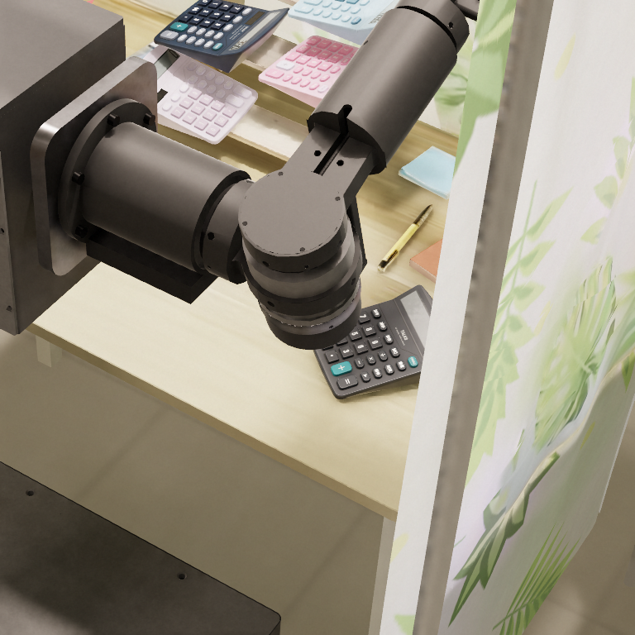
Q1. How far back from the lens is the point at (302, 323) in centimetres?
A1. 131 centimetres.

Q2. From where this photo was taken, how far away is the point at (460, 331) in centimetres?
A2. 124 centimetres.

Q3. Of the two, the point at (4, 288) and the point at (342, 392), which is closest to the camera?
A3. The point at (4, 288).

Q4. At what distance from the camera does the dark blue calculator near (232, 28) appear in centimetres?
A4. 204 centimetres.

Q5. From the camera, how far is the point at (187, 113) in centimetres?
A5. 201 centimetres.

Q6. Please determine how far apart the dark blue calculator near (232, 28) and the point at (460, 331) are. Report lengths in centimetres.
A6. 91 centimetres.

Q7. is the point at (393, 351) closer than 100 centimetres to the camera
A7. No.

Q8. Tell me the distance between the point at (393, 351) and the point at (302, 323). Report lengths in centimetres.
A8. 48 centimetres.

